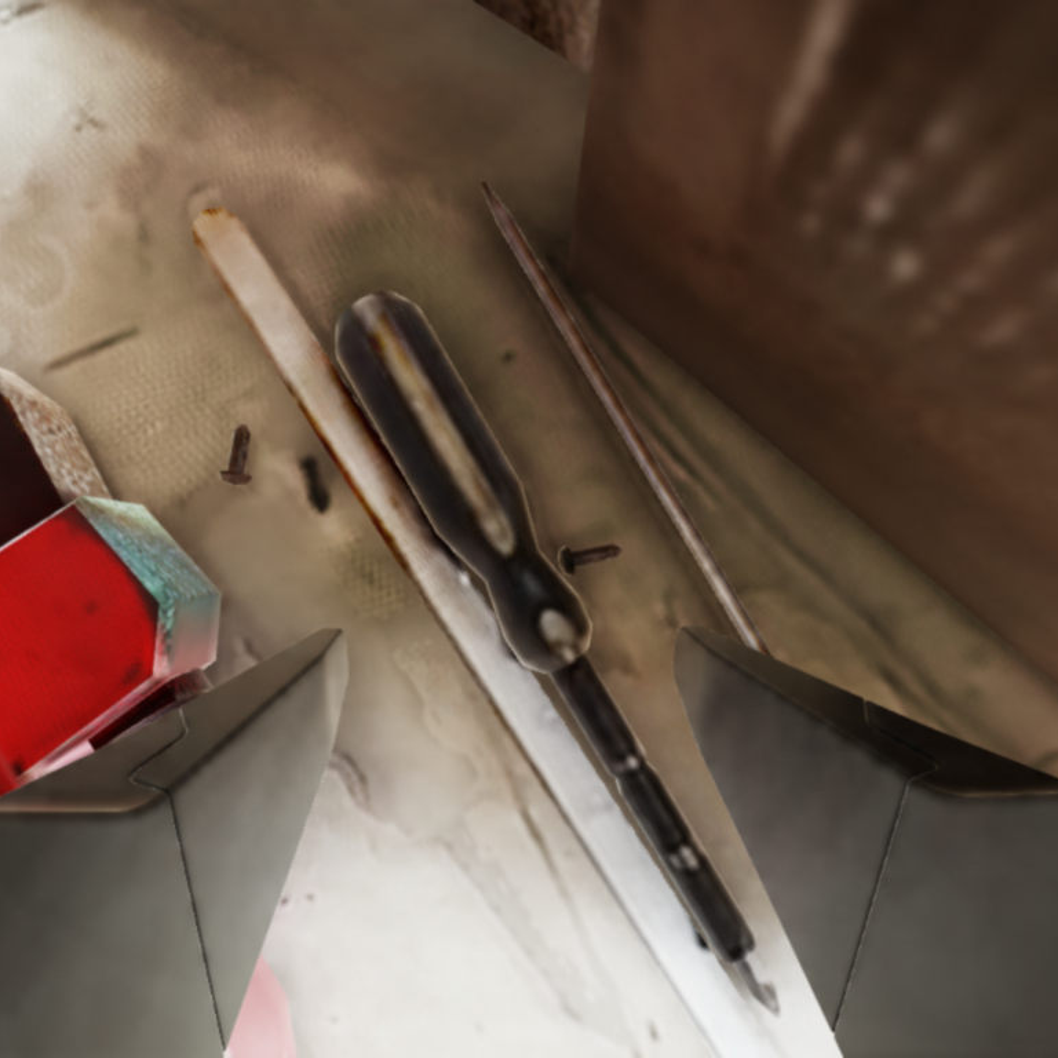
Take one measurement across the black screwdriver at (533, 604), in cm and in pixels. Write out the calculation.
Real span: about 17.4 cm
Edges: (359, 299), (764, 1008)
Apparent span = sqrt((764 - 359)^2 + (1008 - 299)^2) = 817 px
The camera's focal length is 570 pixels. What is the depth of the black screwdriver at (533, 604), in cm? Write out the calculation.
Distance from the camera = focal length * real span / apparent span = 570 * 17.4 / 817 = 12.1 cm
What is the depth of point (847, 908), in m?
0.06
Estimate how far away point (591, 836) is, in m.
0.13
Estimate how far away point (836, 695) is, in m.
0.07
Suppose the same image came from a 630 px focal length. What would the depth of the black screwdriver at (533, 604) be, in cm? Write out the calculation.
Distance from the camera = focal length * real span / apparent span = 630 * 17.4 / 817 = 13.4 cm
